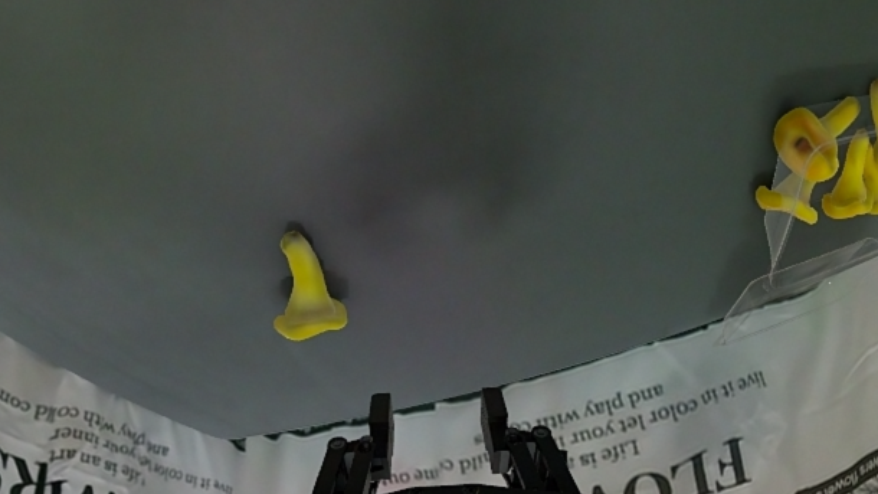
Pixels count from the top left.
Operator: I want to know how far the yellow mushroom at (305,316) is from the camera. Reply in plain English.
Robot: The yellow mushroom at (305,316) has a depth from the camera of 21.7cm.
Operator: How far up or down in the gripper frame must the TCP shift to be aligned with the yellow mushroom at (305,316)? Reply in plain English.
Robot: The up/down offset of the yellow mushroom at (305,316) from the tool axis, in the gripper's own frame, is 1.4cm up.
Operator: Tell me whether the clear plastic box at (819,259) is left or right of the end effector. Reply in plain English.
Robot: With the gripper as reference, the clear plastic box sits to the right.
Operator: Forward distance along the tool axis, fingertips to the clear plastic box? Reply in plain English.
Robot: Counting only the direction the gripper points, the clear plastic box is ahead of the jaw tips by 4.8cm.
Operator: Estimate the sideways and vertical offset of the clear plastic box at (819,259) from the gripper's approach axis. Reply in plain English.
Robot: The alignment correction needed for the clear plastic box at (819,259) in the gripper's frame is 25.4cm right and 5.8cm up.
